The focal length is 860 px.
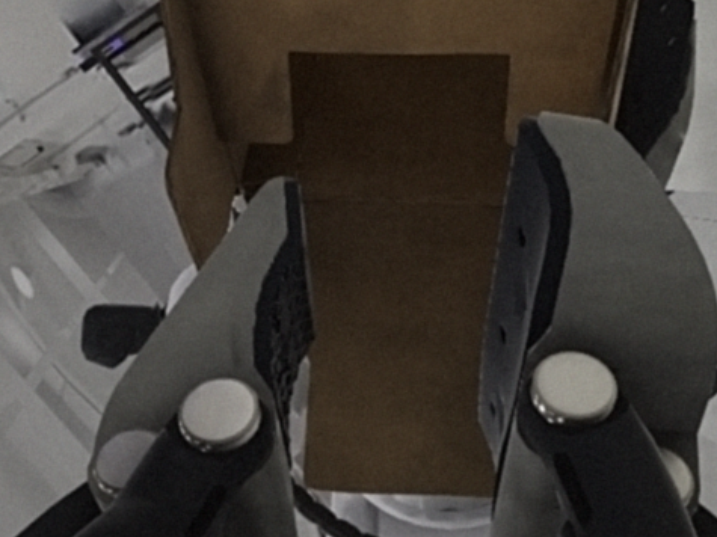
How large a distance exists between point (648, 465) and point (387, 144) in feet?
0.445

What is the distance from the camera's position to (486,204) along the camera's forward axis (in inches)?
7.32

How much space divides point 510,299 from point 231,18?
0.080m

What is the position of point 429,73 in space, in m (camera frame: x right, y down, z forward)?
(0.018, -0.049, 0.217)

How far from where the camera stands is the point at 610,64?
0.538ft

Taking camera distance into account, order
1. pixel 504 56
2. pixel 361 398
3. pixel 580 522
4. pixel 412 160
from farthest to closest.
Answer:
1. pixel 504 56
2. pixel 412 160
3. pixel 361 398
4. pixel 580 522

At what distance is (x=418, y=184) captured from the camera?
0.624 feet

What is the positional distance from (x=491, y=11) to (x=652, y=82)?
5.4 cm

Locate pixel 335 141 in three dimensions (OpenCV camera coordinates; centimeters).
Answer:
(-0.5, -3.0, 20.1)

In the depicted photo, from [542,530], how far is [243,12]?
0.343 feet

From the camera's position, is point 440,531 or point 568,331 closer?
point 568,331

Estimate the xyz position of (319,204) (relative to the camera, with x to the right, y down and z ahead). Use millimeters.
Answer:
(-9, -14, 188)

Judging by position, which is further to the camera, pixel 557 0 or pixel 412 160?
pixel 412 160

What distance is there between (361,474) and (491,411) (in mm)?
46

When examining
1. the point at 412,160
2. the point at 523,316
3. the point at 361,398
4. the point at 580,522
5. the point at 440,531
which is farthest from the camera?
the point at 440,531

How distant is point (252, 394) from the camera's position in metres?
0.087

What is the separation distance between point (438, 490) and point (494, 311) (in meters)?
0.062

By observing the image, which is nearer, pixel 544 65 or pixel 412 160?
pixel 544 65

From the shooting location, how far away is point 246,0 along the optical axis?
0.500ft

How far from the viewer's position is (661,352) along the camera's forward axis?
0.279 ft

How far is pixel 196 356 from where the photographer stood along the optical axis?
0.101 metres

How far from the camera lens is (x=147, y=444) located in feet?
0.303

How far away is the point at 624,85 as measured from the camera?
0.196 meters
